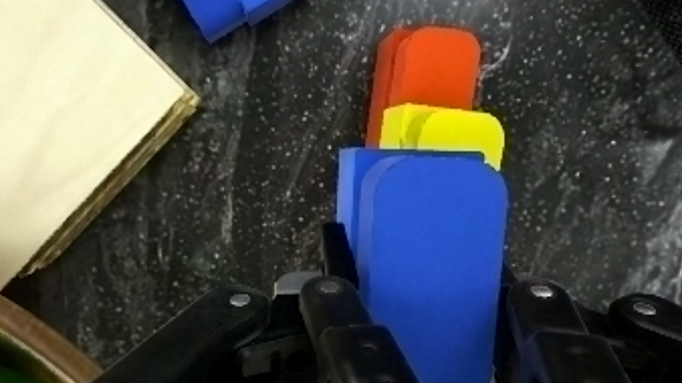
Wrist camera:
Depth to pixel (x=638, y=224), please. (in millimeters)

315 millimeters

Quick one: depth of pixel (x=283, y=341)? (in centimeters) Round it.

12 centimeters

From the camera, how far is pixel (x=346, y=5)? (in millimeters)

289 millimeters

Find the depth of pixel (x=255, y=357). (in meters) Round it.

0.11 meters

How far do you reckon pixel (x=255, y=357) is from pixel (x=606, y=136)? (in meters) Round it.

0.25 meters

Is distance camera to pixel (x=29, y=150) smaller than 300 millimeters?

yes

